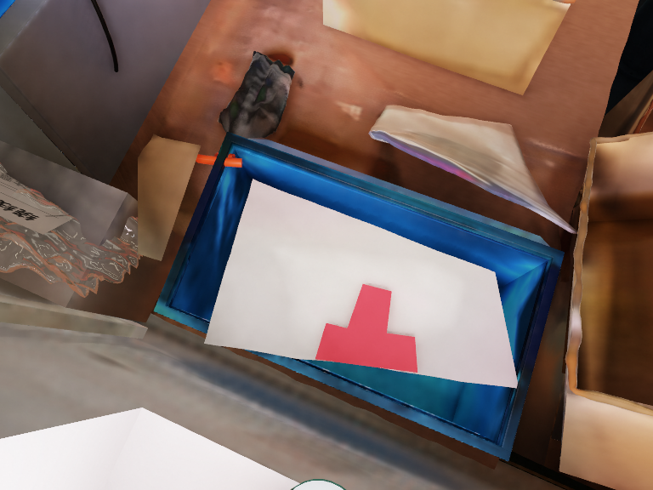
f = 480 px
(1) how far away is the white bag near (495,172) from the camera in this shot
Use cm. No need to be exact.
Solution: From the look of it, the white bag near (495,172) is 50 centimeters from the camera.
(2) How far from the camera would you say the spot at (195,167) is in cm? No need to be exact.
Solution: From the lens, the spot at (195,167) is about 70 centimeters away.
(3) In terms of distance from the camera, by what margin does the spot at (131,185) exceed the spot at (308,193) in cm? No need to be exact.
Solution: The spot at (131,185) is farther from the camera than the spot at (308,193) by 16 centimeters.
(4) Judge whether the spot at (576,32) lies more than 30 centimeters away from the camera. True or false?
Solution: True
(5) Let me know the depth of the spot at (119,65). Use cm. No need to be exact.
Solution: The distance between the camera and the spot at (119,65) comes out to 62 centimeters.
